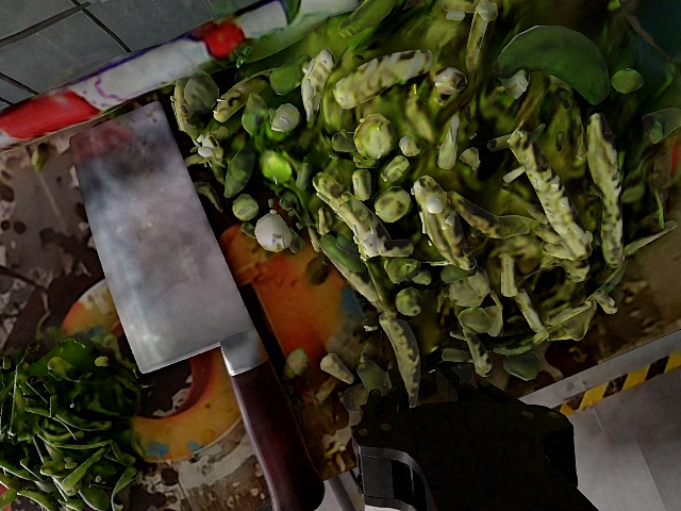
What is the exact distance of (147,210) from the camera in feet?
0.677

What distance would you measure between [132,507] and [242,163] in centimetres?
26.6

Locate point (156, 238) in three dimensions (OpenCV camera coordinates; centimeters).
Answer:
(-13.1, -1.2, 20.6)

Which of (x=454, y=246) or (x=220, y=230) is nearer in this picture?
(x=454, y=246)

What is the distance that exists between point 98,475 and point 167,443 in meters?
0.051

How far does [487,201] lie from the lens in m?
0.163

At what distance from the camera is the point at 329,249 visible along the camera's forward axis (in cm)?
19.5

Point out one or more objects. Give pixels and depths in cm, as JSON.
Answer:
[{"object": "cleaver", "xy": [133, 158], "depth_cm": 20.7}, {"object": "round vegetable slice", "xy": [281, 236], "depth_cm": 19.4}, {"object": "tapered vegetable chunk", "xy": [332, 360], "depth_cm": 20.4}]

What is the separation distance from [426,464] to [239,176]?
0.182 meters

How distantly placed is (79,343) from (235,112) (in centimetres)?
20.0

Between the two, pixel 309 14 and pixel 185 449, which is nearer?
pixel 309 14

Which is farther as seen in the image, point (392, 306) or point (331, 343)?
point (331, 343)

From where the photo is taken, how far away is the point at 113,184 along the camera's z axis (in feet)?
0.683

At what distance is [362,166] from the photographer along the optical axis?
162 millimetres

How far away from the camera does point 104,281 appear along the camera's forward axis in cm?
21.3

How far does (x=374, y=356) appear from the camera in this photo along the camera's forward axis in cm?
21.3

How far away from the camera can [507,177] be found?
0.162 metres

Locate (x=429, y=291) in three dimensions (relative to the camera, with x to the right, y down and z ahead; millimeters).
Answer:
(60, 24, 194)
